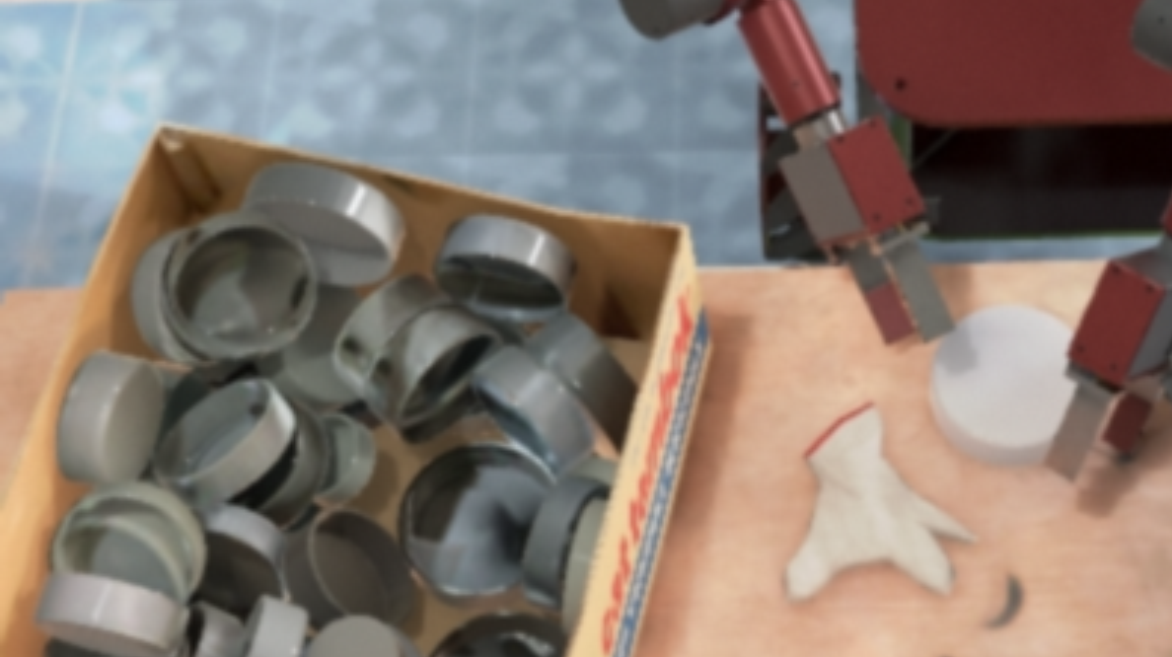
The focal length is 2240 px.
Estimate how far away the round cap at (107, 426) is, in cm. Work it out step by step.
Actual size: about 9.0 cm
Edges: (95, 488), (122, 355)
Apparent size = sqrt((122 - 95)^2 + (488 - 355)^2) = 136 px
Distance = focal length * actual size / apparent size = 2240 * 9.0 / 136 = 148.2 cm
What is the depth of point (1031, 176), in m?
1.989
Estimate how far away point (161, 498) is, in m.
1.488
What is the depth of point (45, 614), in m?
1.449
